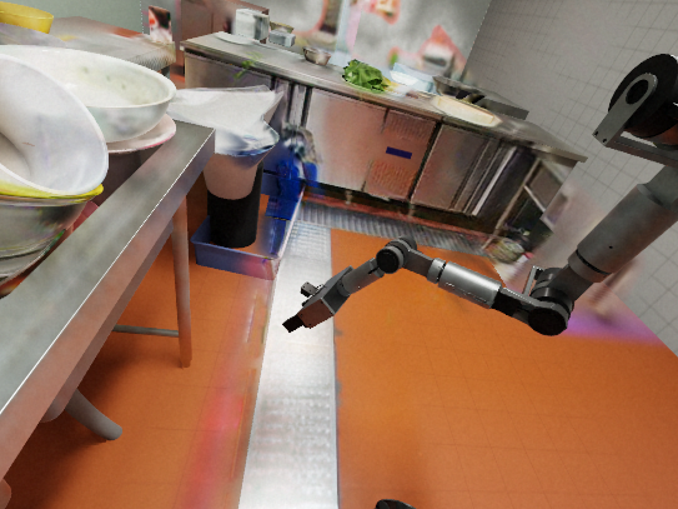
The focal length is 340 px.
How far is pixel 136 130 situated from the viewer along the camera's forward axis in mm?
623

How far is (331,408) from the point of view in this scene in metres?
1.233

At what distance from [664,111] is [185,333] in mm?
1210

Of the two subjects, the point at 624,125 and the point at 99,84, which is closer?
the point at 624,125

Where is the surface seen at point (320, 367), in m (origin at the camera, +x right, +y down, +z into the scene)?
(-0.072, 0.456, 1.366)

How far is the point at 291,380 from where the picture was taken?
1.287 metres

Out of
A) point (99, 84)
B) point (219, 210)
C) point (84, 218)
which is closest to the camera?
point (84, 218)

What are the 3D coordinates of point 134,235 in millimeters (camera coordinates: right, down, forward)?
(-261, -22, 452)

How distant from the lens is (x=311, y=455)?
1086 mm

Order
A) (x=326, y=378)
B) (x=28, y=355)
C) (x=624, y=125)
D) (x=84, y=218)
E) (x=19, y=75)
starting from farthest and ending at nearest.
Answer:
(x=326, y=378) → (x=84, y=218) → (x=19, y=75) → (x=624, y=125) → (x=28, y=355)

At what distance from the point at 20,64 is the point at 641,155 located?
0.753m

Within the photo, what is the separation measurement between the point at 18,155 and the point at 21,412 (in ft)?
1.472

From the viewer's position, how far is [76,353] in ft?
1.151

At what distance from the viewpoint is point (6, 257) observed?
47.3cm

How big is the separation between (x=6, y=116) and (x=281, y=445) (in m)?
1.036

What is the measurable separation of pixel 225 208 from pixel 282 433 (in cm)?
106.4

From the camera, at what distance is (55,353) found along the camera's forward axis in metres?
0.316

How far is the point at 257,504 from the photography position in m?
0.950

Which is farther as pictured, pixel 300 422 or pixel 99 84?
pixel 300 422

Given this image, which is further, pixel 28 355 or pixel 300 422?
pixel 300 422

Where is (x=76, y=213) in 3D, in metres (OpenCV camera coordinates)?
(-0.387, -0.059, 0.528)

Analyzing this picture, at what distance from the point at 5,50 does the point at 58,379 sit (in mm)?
643

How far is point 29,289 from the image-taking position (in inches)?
14.15
